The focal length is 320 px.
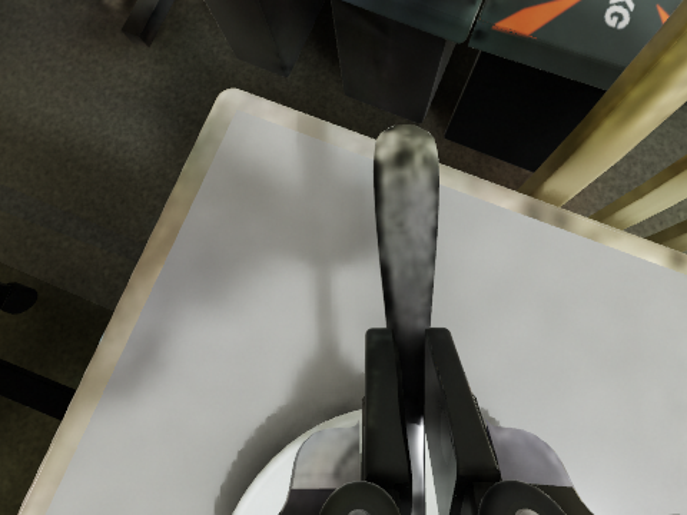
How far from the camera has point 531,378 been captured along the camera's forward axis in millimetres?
129

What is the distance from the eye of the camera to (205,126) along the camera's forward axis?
0.158 m

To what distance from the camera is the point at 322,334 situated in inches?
5.52

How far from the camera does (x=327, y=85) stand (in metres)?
0.978

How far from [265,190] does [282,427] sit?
104 mm

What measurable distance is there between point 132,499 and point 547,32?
69.0cm

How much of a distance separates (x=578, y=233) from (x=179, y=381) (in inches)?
7.40

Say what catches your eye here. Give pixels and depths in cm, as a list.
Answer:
- chair (607, 132): 17.3 cm

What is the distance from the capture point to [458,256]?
5.46 inches

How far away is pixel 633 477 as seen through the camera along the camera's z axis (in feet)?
0.395

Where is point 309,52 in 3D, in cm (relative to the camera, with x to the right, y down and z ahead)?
(-9.5, -63.4, 99.7)

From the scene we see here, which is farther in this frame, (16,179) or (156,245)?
(16,179)

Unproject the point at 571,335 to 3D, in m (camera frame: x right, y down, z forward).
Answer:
(0.100, 0.034, 0.130)

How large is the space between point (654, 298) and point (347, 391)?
0.142m

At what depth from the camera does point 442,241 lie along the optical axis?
140 millimetres

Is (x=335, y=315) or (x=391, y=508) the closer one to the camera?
(x=391, y=508)

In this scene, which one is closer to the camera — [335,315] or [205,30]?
[335,315]

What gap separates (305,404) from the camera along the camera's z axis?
13.7 centimetres
